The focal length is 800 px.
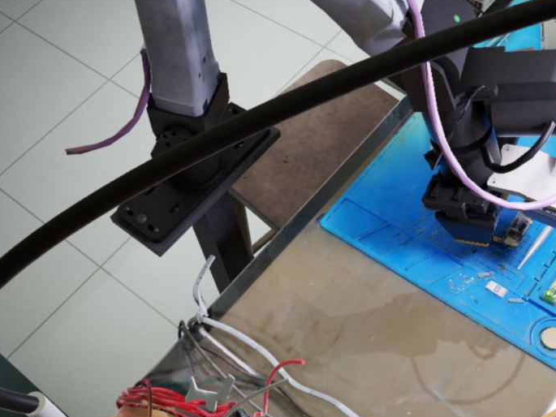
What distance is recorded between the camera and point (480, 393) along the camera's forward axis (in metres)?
0.757

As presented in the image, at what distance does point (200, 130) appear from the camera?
0.805 meters

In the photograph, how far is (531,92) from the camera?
63.9 cm

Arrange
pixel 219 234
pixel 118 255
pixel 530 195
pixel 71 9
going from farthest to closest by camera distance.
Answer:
pixel 71 9 → pixel 118 255 → pixel 219 234 → pixel 530 195

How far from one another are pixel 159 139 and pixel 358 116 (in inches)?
20.68

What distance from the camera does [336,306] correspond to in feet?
2.712

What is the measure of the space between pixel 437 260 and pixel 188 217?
28.0cm

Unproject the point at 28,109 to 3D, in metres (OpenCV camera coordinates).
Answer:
(-0.643, -0.257, 2.076)

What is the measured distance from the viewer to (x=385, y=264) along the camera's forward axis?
842 mm

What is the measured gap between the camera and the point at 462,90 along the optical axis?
0.653 metres

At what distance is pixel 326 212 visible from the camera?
89.2 centimetres

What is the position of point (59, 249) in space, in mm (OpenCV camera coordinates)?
(-495, 93, 1820)

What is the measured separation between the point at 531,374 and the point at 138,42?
1.645m

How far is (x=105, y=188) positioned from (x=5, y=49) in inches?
78.81

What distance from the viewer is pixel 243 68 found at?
6.751ft

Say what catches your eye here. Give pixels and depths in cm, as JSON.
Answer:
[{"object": "green screwdriver", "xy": [553, 299], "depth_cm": 78.1}, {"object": "silver craft knife", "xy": [545, 234], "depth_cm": 82.9}, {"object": "white cable", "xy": [324, 397], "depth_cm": 73.9}, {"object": "phone logic board", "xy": [522, 227], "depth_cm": 84.1}]

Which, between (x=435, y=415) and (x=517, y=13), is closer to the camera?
(x=517, y=13)

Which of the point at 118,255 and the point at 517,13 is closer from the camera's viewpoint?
the point at 517,13
